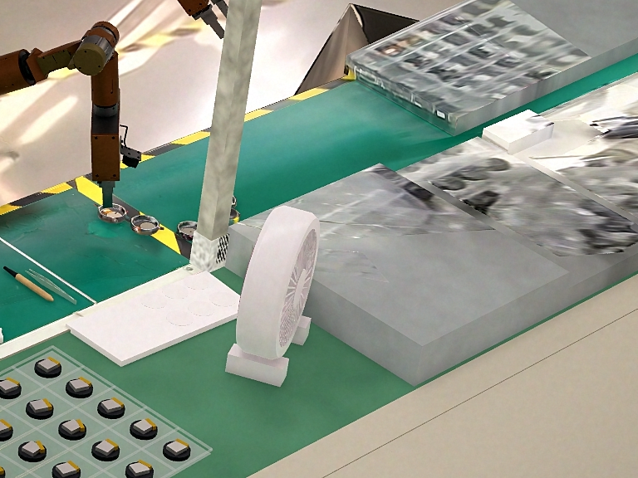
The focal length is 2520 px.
What's the range from the camera to the tweezers at (48, 284)?
12.7 feet

Which has the lower depth value, the spot at pixel (425, 70) or the white fan at (265, 335)?
The white fan at (265, 335)

How far is the silver watch case at (119, 210) from me, looking through this camera?
13.5 feet

Which one is closer up, the spot at pixel (534, 173) or the spot at pixel (75, 437)?
The spot at pixel (75, 437)

What's the straight distance from the tweezers at (48, 284) over to the white fan at (265, 335)?
1.3 feet

